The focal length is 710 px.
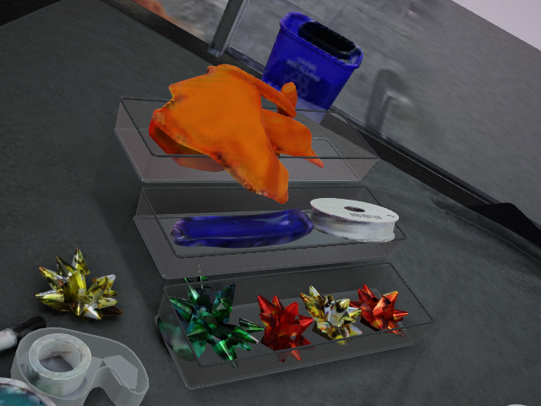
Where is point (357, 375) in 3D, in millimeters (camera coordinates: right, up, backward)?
(74, -148, -609)

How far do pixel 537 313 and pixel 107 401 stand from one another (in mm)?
527

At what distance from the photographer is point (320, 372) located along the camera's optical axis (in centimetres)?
59.4

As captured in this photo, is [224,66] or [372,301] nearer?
[224,66]

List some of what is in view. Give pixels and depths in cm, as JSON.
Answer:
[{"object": "red bow", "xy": [285, 326], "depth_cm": 59.0}, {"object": "gold bow", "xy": [74, 293], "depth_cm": 53.4}, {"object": "small tape roll", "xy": [56, 359], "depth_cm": 49.1}, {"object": "blue cylinder", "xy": [197, 231], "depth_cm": 58.1}, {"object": "green bow", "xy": [201, 316], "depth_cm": 54.4}, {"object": "orange cloth", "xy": [200, 120], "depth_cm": 57.9}]

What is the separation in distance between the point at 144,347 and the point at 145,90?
0.37 m

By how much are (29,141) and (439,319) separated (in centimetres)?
43.9

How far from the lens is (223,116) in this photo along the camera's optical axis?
587 millimetres

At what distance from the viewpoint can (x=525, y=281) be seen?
2.802ft

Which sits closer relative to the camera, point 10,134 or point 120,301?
point 120,301

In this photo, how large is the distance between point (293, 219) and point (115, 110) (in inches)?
9.79

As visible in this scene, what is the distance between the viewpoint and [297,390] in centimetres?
56.8

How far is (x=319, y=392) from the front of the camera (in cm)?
57.5

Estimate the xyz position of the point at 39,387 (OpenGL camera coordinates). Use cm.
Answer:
(-15.0, -12.0, -46.2)

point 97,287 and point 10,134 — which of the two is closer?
point 97,287

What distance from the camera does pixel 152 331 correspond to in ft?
1.81

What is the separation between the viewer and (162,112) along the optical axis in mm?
573

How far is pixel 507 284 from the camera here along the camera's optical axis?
831mm
